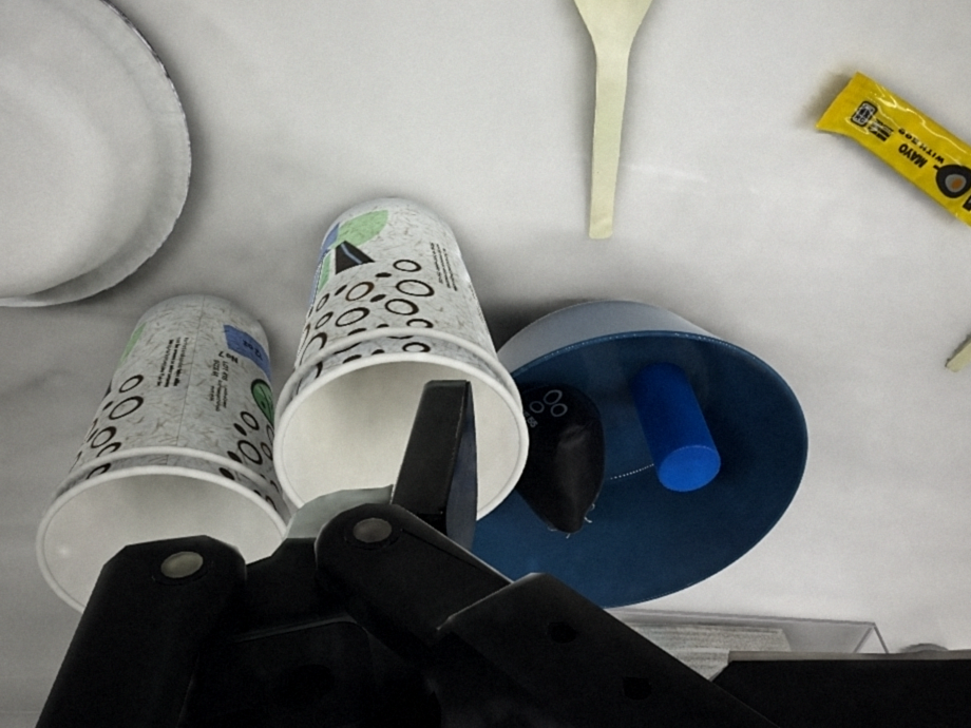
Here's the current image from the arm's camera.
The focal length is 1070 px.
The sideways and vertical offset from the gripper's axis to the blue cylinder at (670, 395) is 0.03 m to the right and 0.14 m down.
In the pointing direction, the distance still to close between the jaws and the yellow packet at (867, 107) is 0.31 m.
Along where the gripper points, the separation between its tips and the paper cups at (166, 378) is 0.22 m.
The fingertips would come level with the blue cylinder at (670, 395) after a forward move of 0.31 m.
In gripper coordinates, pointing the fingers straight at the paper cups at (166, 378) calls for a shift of 0.18 m to the left and 0.10 m down.
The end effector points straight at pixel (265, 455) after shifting 0.14 m to the left and 0.12 m down.
